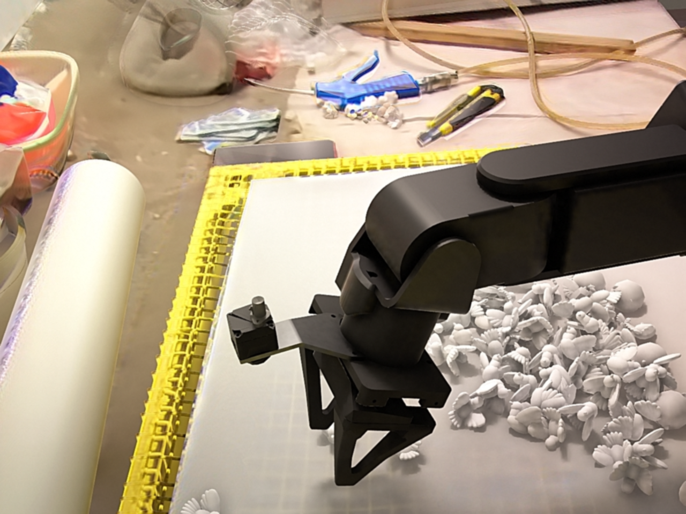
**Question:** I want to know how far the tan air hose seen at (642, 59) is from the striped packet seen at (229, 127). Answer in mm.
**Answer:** 599

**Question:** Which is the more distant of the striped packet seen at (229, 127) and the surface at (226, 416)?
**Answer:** striped packet seen at (229, 127)

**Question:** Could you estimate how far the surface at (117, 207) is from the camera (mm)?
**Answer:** 889

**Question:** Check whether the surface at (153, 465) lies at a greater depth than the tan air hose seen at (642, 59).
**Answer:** no

